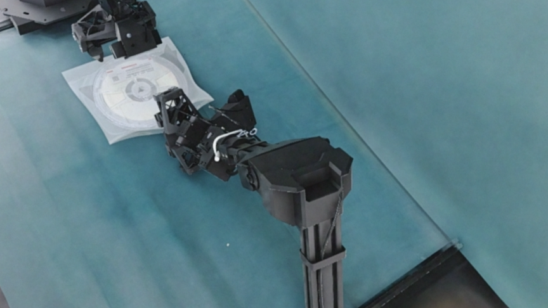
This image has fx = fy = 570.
Q: So how far away from us is the spot at <158, 275> in this picture? Give it in meters. Tell me briefly.
A: Seen from the camera, the spot at <158, 275> lies at a depth of 0.94 m.
Q: I'm wondering how far the spot at <366, 246> is from the spot at <493, 251>. Give it in meters. Tell me briefly.
A: The distance separating the spot at <493, 251> and the spot at <366, 246> is roughly 0.22 m.
Q: How far into the scene is the spot at <366, 246>, counting from the camera? Give it in meters. Tell me briefly.
A: Relative to the camera, the spot at <366, 246> sits at a depth of 1.02 m.
Q: distance camera the spot at <502, 253>
Give it in meters. Tell me briefly.
A: The range from the camera to the spot at <502, 253> is 0.97 m.
Q: What's the length of the vector from the spot at <474, 36> to the spot at <512, 94>? Give it in meters. Tell me briefly.
A: As the crow flies, the spot at <474, 36> to the spot at <512, 94> is 0.10 m.
